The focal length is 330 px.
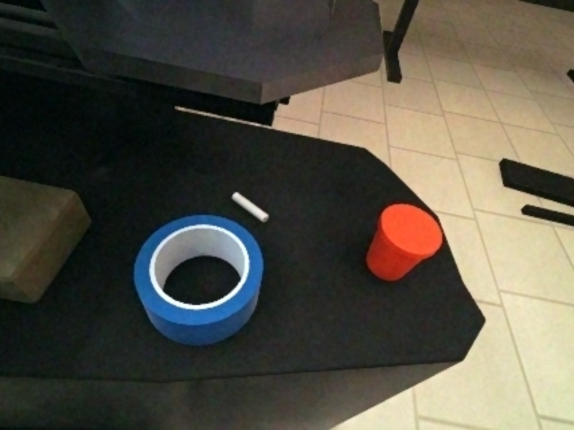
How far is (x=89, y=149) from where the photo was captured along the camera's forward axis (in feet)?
1.288

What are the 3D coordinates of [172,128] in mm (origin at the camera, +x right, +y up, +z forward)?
(-149, 113, 424)

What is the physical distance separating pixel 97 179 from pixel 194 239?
158 millimetres

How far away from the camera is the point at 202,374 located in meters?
0.257

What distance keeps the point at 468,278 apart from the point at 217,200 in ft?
3.186

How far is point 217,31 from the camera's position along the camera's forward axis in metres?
0.124

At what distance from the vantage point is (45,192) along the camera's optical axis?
283mm

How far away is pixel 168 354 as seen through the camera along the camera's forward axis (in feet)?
0.861

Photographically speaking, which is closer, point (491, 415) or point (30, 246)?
point (30, 246)

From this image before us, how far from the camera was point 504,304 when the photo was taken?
1.010m

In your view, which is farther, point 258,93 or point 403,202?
point 403,202

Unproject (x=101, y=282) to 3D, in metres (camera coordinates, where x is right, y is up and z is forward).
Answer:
(-0.167, -0.061, 0.291)

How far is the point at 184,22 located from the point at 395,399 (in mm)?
897

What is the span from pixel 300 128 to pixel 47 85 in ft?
3.682

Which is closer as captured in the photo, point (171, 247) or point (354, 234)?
point (171, 247)

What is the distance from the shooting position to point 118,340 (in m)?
0.263

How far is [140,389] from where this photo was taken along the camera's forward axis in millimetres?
270

